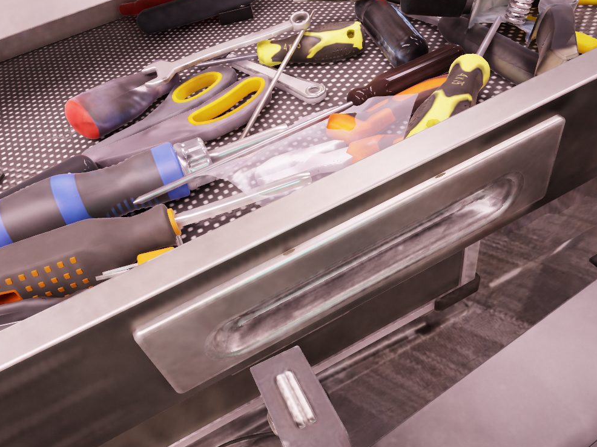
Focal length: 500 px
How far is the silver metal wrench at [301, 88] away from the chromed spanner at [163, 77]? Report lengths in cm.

roughly 9.7 cm

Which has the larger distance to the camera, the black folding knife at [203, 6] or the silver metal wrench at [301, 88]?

The black folding knife, by depth.

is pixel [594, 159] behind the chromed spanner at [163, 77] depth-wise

No.

